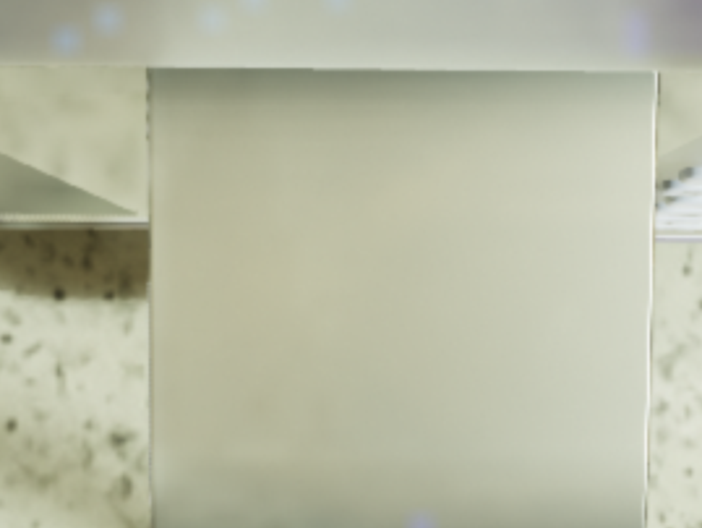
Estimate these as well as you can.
For the log: distance between point x=431, y=320 and point x=76, y=369?
[a] 171 mm [b] 262 mm
b
For the log: distance between point x=270, y=32 and point x=189, y=393?
24 mm
For the log: distance between point x=421, y=50 and point x=272, y=87?
12 mm
distance camera point x=270, y=32
[a] 45 mm [b] 69 mm [c] 29 mm [d] 105 mm
d
Which object lies further away from the lens, point x=76, y=369 or point x=431, y=320?
[a] point x=431, y=320 [b] point x=76, y=369
b
Give the depth of point x=189, y=393 relative to the camera.
[a] 79 mm [b] 53 mm [c] 174 mm [d] 117 mm
d
At what distance from the camera does point x=421, y=50 appear?
[a] 431 mm [b] 106 mm [c] 214 mm
b
camera to point x=176, y=247 distance pls
[a] 116 mm [b] 185 mm
a
